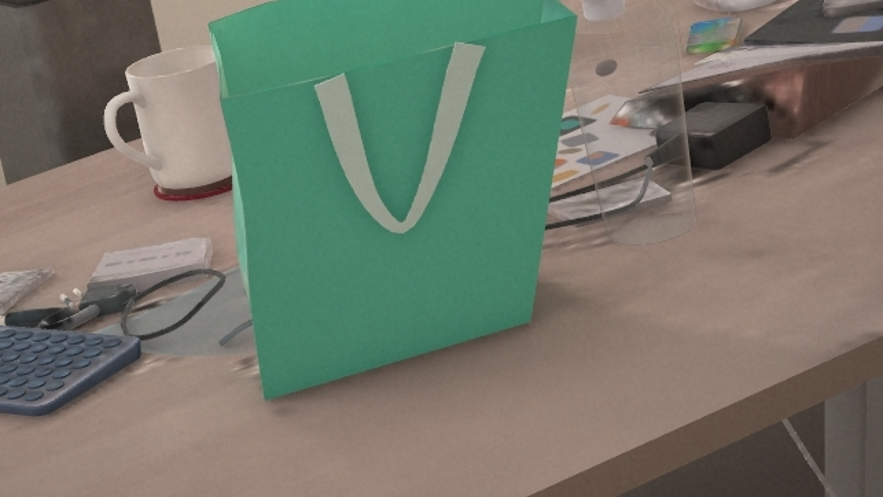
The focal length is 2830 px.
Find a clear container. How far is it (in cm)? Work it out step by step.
Location: (632, 180)
Edges: (575, 106), (683, 97)
Size in pixels = sqrt((683 - 575)**2 + (106 - 97)**2) = 108 px
Physical size ~ 7.9 cm
Depth = focal length * physical size / size in pixels = 2830 * 7.9 / 108 = 207.0 cm
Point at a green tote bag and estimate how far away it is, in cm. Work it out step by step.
Location: (350, 245)
Edges: (233, 202), (557, 149)
Size in pixels = sqrt((557 - 233)**2 + (202 - 149)**2) = 328 px
Physical size ~ 22.7 cm
Depth = focal length * physical size / size in pixels = 2830 * 22.7 / 328 = 195.9 cm
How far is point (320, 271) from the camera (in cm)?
188.7
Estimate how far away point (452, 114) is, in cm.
184.8
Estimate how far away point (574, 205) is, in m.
2.185
